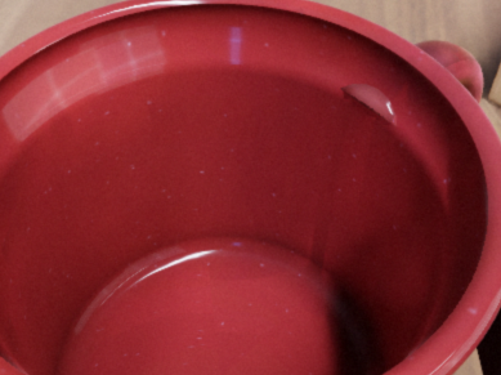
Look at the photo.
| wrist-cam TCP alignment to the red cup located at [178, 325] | 0.7 centimetres to the left and 3.5 centimetres down. |
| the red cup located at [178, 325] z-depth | 16.4 centimetres. |
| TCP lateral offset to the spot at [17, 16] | 7.6 centimetres to the left. |
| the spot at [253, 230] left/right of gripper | Right. |
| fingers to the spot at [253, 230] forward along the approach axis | 5.1 centimetres. |
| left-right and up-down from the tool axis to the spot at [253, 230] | 1.1 centimetres to the right and 2.0 centimetres down. |
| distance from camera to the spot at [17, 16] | 25.7 centimetres. |
